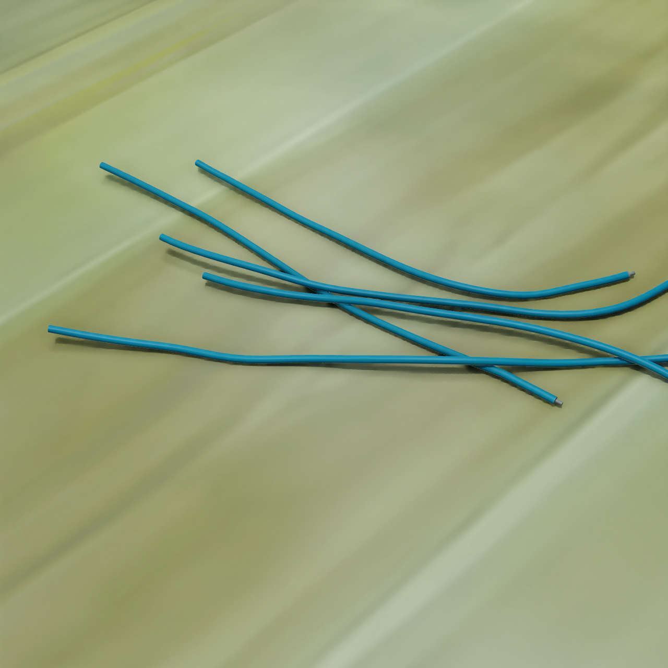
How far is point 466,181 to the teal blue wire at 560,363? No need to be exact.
It comes to 0.08 m.

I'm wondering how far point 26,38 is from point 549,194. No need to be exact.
Just about 0.21 m.

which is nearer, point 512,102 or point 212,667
Point 212,667 is nearer the lens.

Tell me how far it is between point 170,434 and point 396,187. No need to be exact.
Roughly 0.11 m.

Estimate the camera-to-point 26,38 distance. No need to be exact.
0.41 m, roughly.

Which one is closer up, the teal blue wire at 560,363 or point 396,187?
That's the teal blue wire at 560,363.

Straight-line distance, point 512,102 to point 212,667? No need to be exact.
About 0.22 m apart.

